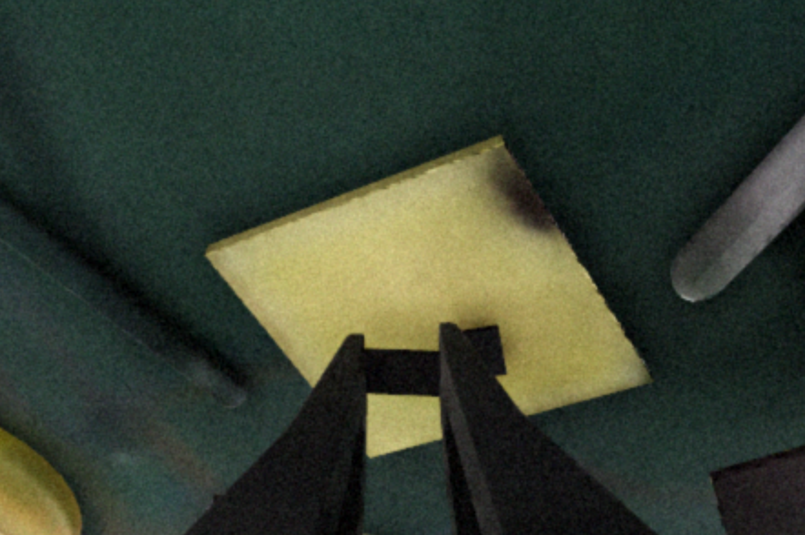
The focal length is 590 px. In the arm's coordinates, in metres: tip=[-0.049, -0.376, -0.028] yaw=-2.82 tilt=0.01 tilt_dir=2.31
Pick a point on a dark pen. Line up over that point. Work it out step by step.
Dark pen: at (201, 373)
Going straight down, the gripper lands at: (399, 294)
Offset right in the picture ≈ -0.047 m
Offset up in the picture ≈ -0.020 m
Picture right, in the arm's axes = (cos(yaw), sin(yaw)) = (cos(-2.82), sin(-2.82)) = (-0.949, -0.316)
Picture up, in the arm's axes = (-sin(yaw), cos(yaw)) = (0.316, -0.949)
Move = offset right × picture right + offset up × picture up = -0.047 × (-0.949, -0.316) + (-0.020) × (0.316, -0.949) = (0.038, 0.034) m
Target = tip + move = (-0.049, -0.376) + (0.038, 0.034) = (-0.011, -0.342) m
Length of the move = √(0.038² + 0.034²) = 0.051 m
Lined up already (within 0.02 m)? 0.051 ≥ 0.02, so no
